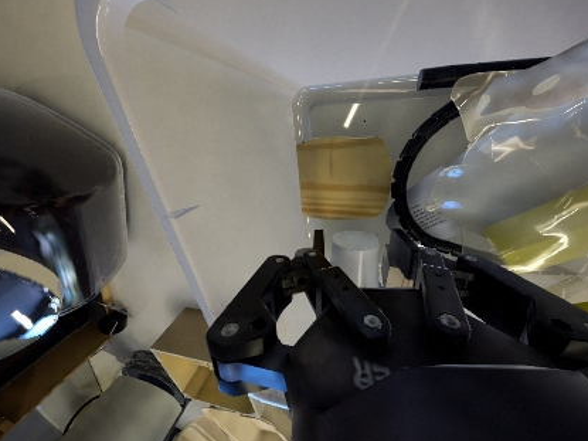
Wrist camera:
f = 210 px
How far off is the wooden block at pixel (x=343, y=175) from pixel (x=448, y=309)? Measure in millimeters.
107
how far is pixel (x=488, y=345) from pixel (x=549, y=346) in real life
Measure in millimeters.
23
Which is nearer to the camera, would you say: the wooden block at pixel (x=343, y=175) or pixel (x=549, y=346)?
pixel (x=549, y=346)
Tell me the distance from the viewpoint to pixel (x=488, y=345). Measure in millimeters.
63
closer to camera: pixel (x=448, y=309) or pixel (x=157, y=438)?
pixel (x=448, y=309)
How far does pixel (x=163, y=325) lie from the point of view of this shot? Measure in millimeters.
393
